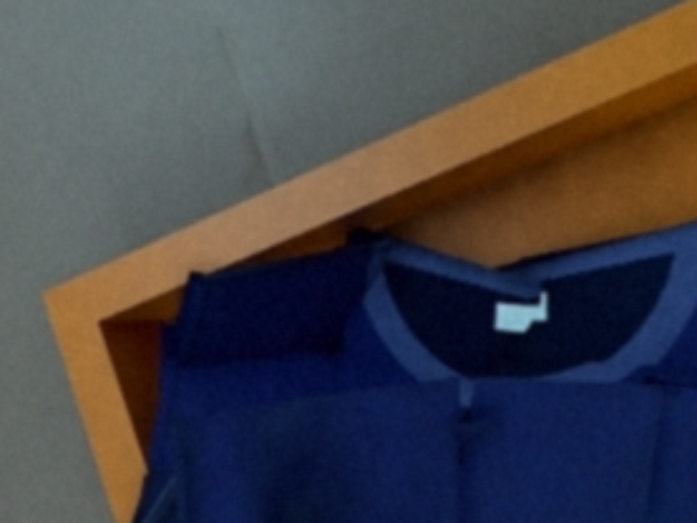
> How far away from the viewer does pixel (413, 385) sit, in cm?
Roughly 21.1 centimetres.
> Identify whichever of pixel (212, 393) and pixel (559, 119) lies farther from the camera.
Pixel (212, 393).
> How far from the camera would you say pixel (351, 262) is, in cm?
Roughly 39.5 centimetres.
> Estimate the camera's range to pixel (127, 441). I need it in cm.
Roughly 38.6 centimetres.
